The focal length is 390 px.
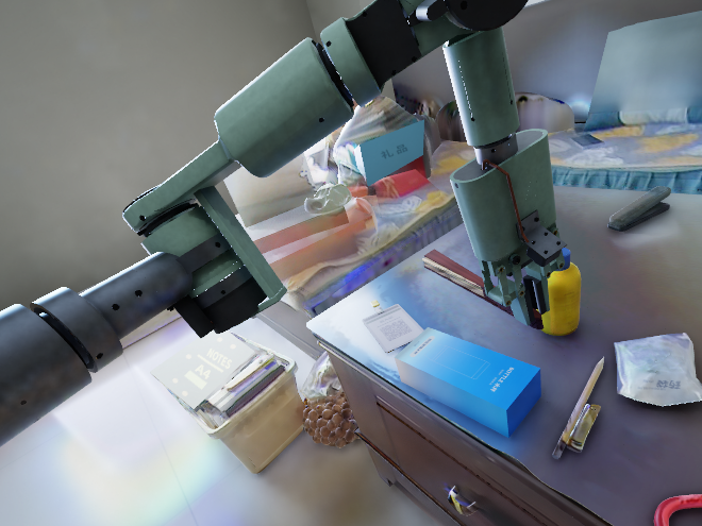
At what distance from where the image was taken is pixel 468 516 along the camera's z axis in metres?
0.613

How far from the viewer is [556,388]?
0.473 meters

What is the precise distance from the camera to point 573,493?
35.5cm

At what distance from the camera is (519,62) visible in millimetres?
1910

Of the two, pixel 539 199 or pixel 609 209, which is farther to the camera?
pixel 609 209

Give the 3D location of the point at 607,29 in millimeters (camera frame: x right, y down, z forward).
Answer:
(990, -871, 1590)

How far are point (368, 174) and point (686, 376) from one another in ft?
4.241

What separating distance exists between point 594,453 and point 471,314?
30.0cm

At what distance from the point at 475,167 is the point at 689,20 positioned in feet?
5.175

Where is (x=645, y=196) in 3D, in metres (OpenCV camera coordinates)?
(0.584, -0.124, 0.773)

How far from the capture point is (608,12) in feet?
5.145

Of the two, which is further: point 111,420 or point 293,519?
point 111,420

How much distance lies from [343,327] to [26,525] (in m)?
1.314

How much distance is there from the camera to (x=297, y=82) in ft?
0.978

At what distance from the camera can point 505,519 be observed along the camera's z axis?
507 mm

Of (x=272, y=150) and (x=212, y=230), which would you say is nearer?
(x=272, y=150)

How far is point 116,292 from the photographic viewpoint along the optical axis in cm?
31.0

